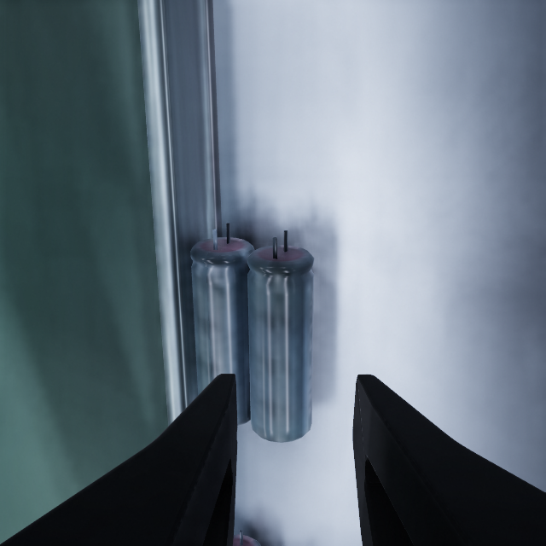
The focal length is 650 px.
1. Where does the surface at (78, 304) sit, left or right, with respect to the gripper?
left
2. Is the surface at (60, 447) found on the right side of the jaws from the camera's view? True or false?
False.
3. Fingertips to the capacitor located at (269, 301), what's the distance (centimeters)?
2.3
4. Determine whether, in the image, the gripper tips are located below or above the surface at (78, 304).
Below.
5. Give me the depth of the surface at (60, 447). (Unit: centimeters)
19.6
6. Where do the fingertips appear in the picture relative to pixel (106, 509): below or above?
Above.
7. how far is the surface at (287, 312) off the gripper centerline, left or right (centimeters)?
0.1 to the left
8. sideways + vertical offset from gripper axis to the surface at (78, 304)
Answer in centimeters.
5.6 to the left, 1.4 down
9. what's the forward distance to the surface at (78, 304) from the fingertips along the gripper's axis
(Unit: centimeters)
6.0
